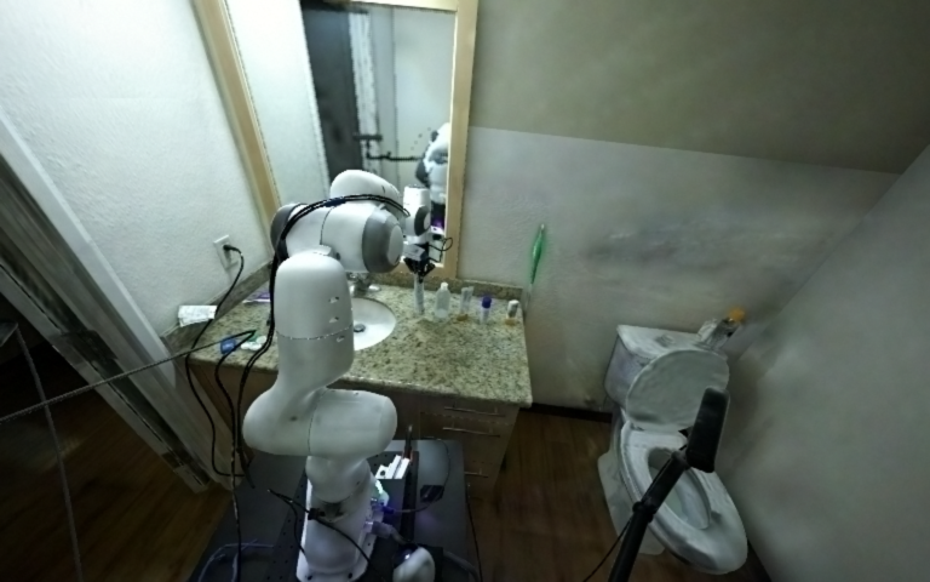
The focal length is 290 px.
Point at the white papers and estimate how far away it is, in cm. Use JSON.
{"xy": [189, 315], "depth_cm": 95.8}
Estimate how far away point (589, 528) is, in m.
1.369
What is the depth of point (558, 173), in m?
1.063
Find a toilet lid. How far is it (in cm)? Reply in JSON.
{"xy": [672, 398], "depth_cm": 125.0}
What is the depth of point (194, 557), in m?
1.167
